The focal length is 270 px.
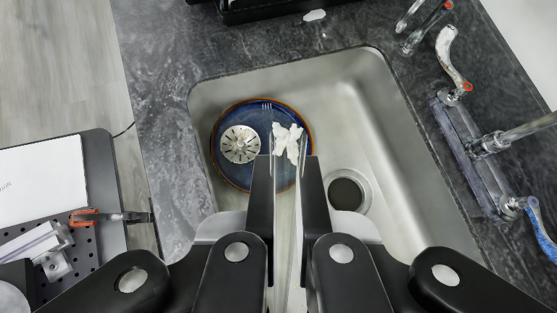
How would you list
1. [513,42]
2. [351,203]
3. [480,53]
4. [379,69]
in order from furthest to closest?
[351,203]
[379,69]
[480,53]
[513,42]

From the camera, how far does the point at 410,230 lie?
581 millimetres

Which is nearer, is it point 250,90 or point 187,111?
point 187,111

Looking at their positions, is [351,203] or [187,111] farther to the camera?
[351,203]

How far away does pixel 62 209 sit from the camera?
50.1 cm

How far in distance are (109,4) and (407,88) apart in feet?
5.638

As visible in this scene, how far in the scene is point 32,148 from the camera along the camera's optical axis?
1.727 feet

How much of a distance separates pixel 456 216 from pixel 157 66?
0.590m

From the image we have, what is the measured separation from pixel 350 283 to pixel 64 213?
1.972 ft

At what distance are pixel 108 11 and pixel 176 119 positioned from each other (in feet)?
4.952

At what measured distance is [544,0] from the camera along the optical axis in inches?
15.27

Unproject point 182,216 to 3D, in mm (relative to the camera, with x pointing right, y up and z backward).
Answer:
(-144, -91, -409)

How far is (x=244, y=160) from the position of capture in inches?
21.81

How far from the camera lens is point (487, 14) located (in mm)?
463

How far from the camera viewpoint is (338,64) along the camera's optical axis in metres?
0.594

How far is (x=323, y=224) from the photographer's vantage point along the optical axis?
65 mm

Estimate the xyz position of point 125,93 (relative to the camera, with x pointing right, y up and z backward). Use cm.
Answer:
(-77.3, 31.8, -138.0)
